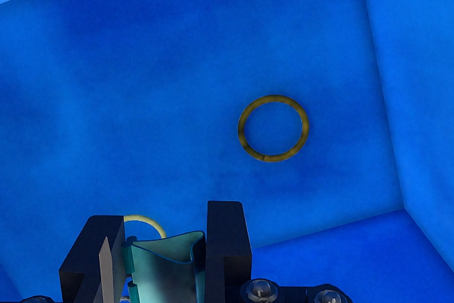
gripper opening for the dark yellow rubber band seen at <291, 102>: 2 centimetres
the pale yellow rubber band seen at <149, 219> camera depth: 14 centimetres
